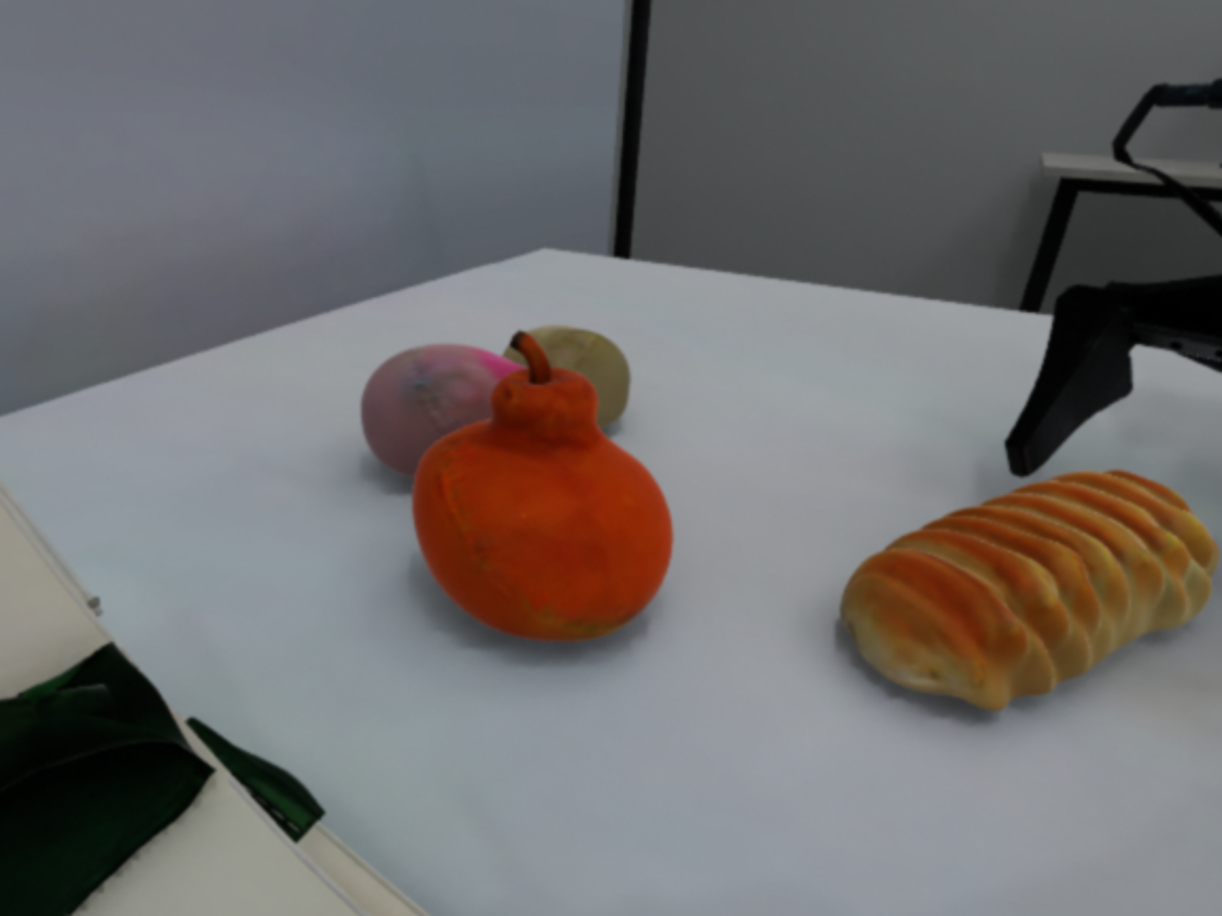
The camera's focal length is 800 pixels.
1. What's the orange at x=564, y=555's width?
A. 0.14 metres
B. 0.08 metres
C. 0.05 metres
B.
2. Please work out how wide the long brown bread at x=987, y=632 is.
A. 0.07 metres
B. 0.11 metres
A.
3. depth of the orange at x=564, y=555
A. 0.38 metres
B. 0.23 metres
B.
